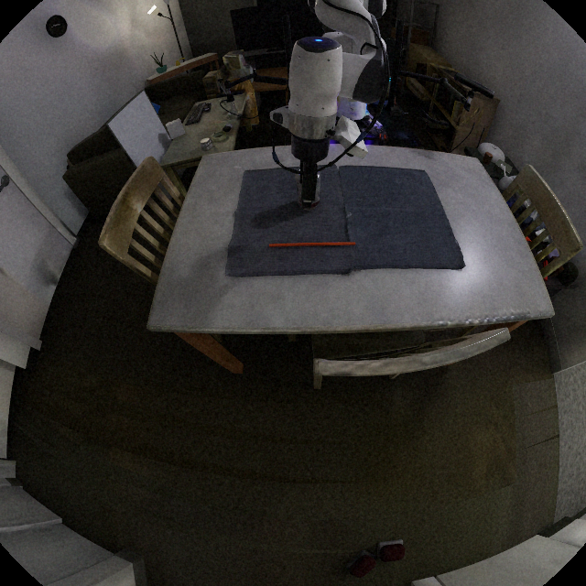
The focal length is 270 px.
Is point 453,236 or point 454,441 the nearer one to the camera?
point 453,236

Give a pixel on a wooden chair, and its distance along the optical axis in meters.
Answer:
(526, 178), 0.683 meters

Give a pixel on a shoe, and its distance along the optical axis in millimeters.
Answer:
(394,552), 729 millimeters

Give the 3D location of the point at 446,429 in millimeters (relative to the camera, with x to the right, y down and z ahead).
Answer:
(775, 692, 1062)

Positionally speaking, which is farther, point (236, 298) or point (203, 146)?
point (203, 146)

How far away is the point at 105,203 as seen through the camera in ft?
5.621

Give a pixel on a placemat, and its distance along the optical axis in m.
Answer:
[394, 236], 0.689 m

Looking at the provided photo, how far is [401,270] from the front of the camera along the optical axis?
0.642 meters

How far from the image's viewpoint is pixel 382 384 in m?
1.214

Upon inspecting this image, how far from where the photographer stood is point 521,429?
38.23 inches

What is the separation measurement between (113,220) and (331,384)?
1147 millimetres

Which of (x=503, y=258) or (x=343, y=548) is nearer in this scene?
(x=503, y=258)

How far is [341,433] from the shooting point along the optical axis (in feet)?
3.682

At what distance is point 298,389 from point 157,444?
0.830 m

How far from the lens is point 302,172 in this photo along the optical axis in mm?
456

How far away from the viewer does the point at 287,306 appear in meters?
0.620

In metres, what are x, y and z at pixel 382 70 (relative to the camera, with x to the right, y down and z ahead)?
(0.158, -0.394, 0.334)

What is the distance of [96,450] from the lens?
109.4cm

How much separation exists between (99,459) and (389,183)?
2030 mm

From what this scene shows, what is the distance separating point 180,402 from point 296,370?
0.640m
